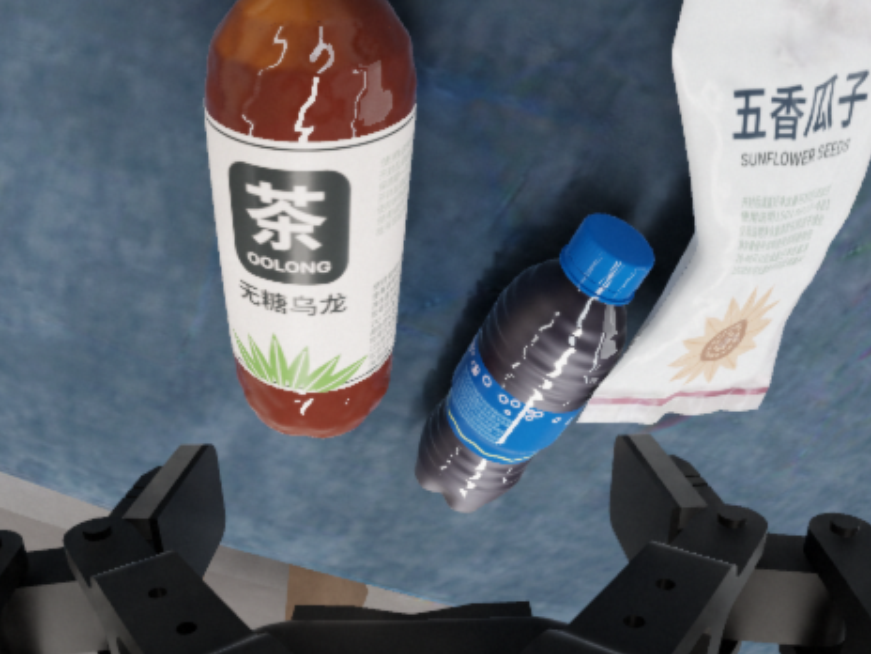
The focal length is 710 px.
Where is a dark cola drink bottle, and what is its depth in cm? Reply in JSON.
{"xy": [545, 320], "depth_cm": 25.7}
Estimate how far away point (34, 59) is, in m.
0.229
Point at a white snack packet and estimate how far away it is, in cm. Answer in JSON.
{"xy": [791, 145], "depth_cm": 19.4}
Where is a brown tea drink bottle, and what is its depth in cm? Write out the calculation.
Pixel: (314, 294)
Endpoints: (213, 203), (407, 203)
Size in pixels = 407 - 213 = 194 px
Real size: about 6.2 cm
Distance = focal length * real size / size in pixels = 710 * 6.2 / 194 = 22.7 cm
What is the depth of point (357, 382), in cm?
26.7
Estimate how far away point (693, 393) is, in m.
0.295
